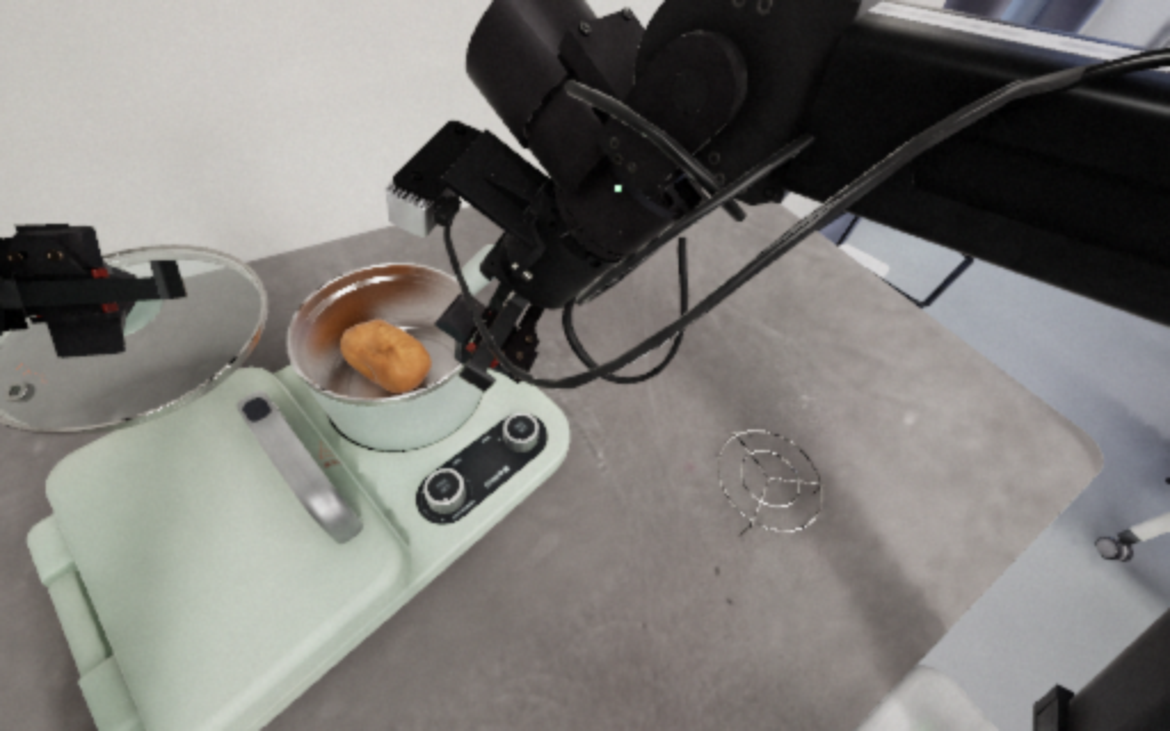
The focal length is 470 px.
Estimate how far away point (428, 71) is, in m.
0.58
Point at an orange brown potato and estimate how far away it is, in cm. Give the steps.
Position in the image: (405, 357)
Edges: (347, 329), (422, 379)
Apparent span = √((422 - 347)² + (379 - 329)²) = 90 px
Real span ≈ 8.7 cm
Distance from the camera = focal length × real span / apparent span = 470 × 8.7 / 90 = 45.4 cm
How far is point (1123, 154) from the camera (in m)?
0.11
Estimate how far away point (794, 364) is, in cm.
61.8
